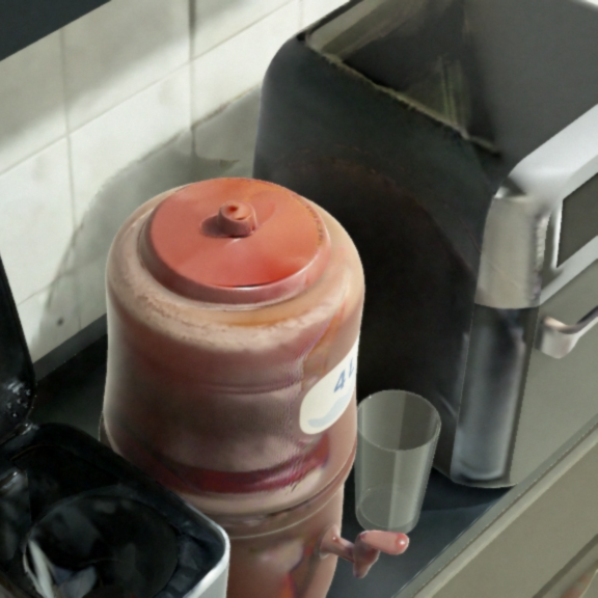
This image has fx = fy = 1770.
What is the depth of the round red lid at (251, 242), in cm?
130.9
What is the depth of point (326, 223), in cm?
134.2
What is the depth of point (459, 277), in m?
1.48
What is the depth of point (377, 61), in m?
1.52
